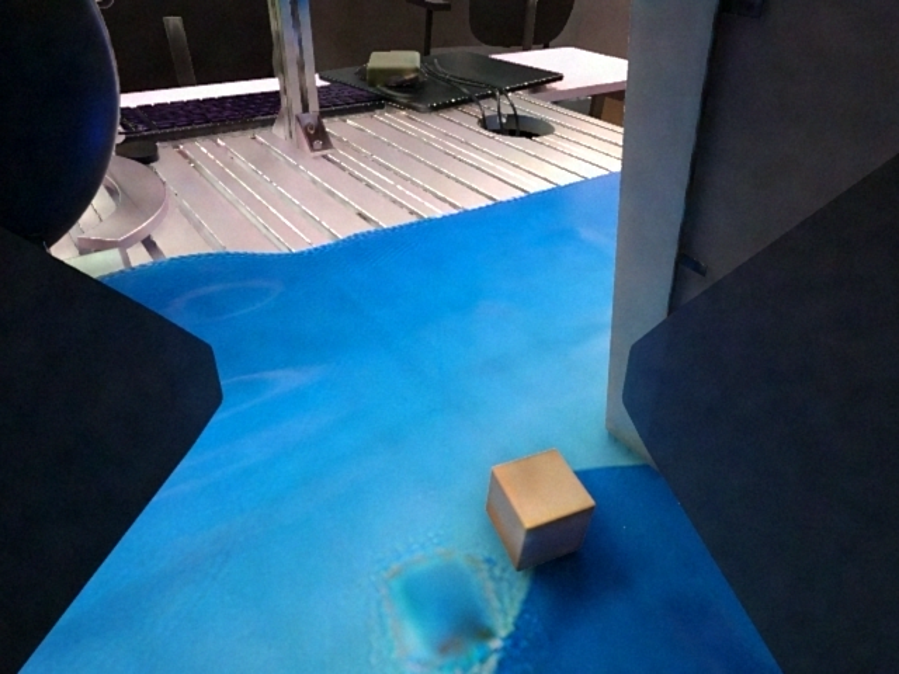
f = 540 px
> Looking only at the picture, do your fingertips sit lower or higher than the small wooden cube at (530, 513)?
Higher
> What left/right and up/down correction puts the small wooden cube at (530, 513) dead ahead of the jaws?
Right 3.4 centimetres; down 9.7 centimetres
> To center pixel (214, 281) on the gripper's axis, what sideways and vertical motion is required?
Left 14.5 centimetres; down 7.4 centimetres
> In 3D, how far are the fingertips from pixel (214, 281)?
29.1 centimetres
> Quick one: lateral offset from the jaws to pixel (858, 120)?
Right 8.9 centimetres
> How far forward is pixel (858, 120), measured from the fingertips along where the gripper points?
3.5 centimetres
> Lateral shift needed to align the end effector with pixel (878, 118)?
Right 9.1 centimetres
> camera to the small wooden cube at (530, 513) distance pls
19.8 centimetres
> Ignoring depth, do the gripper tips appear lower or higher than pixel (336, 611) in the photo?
Higher
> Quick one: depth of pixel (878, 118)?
10.9 centimetres
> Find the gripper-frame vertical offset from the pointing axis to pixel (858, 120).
Up 3.9 centimetres
